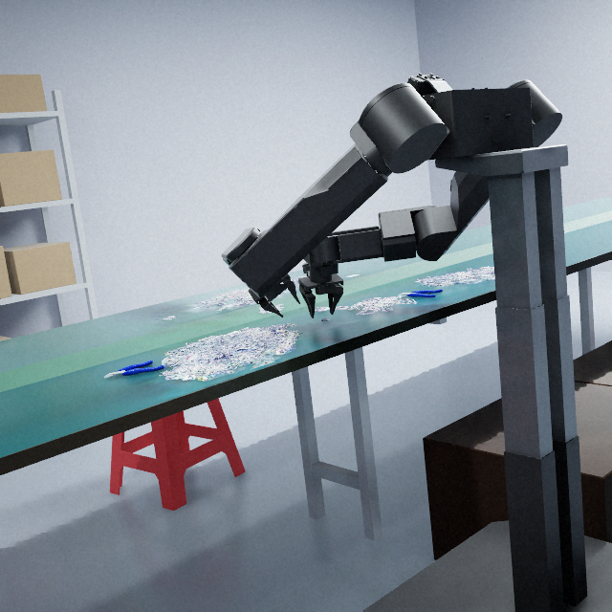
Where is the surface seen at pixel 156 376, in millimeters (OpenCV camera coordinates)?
(-317, 149, 1634)

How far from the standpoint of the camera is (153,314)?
2430 millimetres

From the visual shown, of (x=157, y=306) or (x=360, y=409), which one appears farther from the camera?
(x=157, y=306)

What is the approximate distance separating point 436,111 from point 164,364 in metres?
0.806

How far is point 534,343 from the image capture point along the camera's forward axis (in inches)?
55.28

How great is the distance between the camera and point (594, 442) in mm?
2030

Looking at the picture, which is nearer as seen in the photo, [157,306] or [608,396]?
[608,396]

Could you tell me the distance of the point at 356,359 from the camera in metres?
2.334

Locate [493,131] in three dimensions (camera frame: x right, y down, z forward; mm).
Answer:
(351, -326, 1439)

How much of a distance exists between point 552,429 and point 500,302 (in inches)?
11.42

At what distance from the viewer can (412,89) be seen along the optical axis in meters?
1.335

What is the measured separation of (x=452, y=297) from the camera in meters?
2.113

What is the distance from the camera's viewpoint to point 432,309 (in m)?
1.990

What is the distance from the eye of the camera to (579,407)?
2.299 metres

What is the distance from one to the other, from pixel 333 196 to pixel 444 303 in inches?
30.50

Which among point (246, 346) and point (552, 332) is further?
point (246, 346)

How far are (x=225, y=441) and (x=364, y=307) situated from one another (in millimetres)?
1203

